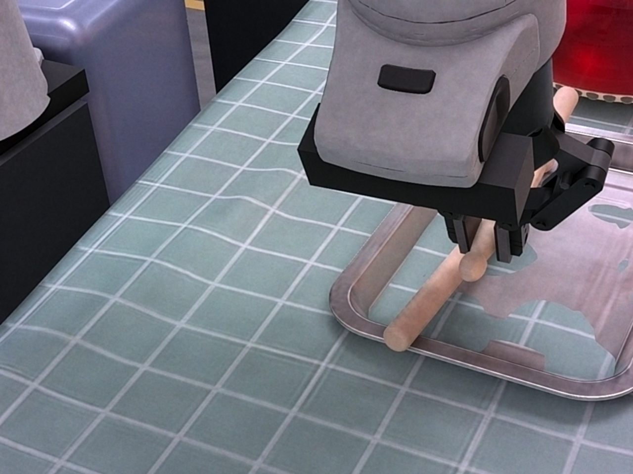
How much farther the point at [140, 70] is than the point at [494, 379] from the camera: 0.446 m.
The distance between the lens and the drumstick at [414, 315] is 0.573 m.
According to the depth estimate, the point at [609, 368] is 0.574 m from the camera.
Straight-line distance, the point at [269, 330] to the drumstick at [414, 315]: 0.093 m.
